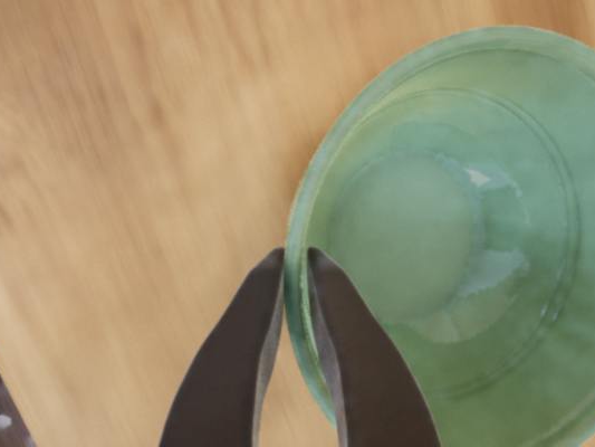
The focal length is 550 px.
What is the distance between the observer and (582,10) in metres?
0.273

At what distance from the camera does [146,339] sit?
22.8cm

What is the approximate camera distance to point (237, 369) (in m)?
0.126

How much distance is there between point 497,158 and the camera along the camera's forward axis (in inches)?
9.59

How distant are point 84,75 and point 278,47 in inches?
3.06

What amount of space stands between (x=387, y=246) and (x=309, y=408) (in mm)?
83

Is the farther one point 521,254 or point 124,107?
point 521,254

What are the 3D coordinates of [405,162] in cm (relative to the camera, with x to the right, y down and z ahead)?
(4.8, -2.7, 24.3)

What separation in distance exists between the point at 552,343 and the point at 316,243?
107 mm

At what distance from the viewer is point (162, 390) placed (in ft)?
0.762

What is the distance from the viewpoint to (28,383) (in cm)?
21.6

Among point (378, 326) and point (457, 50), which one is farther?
point (457, 50)

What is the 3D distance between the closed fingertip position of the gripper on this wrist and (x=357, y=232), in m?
0.066

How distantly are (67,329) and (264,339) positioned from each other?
11.7 cm

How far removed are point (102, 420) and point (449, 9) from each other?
0.234m

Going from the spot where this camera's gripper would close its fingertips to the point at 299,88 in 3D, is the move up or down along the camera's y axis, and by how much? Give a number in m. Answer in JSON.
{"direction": "up", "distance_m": 0.068}

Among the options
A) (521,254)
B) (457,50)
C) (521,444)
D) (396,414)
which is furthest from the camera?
(521,254)

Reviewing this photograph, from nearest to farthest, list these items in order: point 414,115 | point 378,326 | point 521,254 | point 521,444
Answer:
point 378,326, point 521,444, point 414,115, point 521,254

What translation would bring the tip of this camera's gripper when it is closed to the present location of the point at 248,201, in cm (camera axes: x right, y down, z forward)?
(-2.0, -2.0, 5.3)

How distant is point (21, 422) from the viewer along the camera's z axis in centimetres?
108.1

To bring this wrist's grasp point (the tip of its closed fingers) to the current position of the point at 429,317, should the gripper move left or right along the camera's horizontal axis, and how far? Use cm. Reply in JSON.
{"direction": "right", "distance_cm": 6.1}

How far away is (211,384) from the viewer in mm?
122

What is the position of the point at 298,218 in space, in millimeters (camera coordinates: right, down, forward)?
(0, -1, 159)

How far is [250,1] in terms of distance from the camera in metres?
0.224

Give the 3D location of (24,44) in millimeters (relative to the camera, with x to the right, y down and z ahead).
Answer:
(-100, -66, 201)

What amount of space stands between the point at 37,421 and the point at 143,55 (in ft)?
0.495

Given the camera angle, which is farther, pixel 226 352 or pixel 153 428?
pixel 153 428
